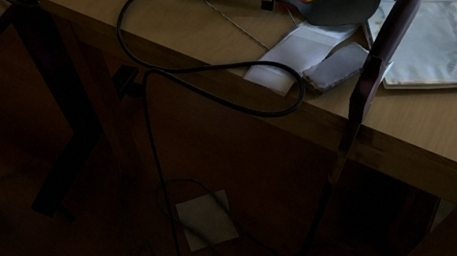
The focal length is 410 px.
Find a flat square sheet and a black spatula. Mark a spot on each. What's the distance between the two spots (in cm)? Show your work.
Flat square sheet: pixel (201, 209), depth ≈ 129.7 cm
Black spatula: pixel (340, 2), depth ≈ 66.0 cm
Difference across the image ≈ 51.9 cm
Depth difference = 129.7 − 66.0 = 63.7 cm
Distance = √(difference across the image² + depth difference²) = √(51.9² + 63.7²) = 82.2 cm
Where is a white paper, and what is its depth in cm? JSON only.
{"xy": [301, 48], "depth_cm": 62.4}
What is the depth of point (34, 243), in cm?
129.7
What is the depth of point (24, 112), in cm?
164.6
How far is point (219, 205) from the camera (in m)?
1.299
